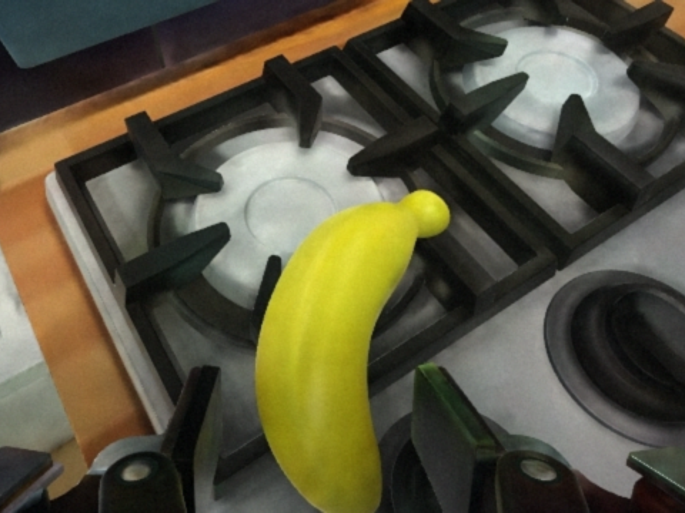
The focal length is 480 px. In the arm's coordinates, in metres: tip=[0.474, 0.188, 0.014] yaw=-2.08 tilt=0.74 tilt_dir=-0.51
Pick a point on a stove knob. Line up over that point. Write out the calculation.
Stove knob: at (671, 364)
Spot straight below the gripper: (315, 396)
Error right in the image ≈ 0.105 m
Error up in the image ≈ 0.011 m
Image right, in the arm's axes = (cos(yaw), sin(yaw)) = (cos(-2.08), sin(-2.08)) = (-0.487, -0.873)
Image up, in the arm's axes = (-sin(yaw), cos(yaw)) = (0.873, -0.487)
Move = error right × image right + error up × image up = 0.105 × (-0.487, -0.873) + 0.011 × (0.873, -0.487) = (-0.042, -0.097) m
Goal = tip + move = (0.474, 0.188) + (-0.042, -0.097) = (0.432, 0.091) m
Length of the move = √((-0.042)² + (-0.097)²) = 0.106 m
Lined up before moving (within 0.02 m)? 0.106 ≥ 0.02, so no
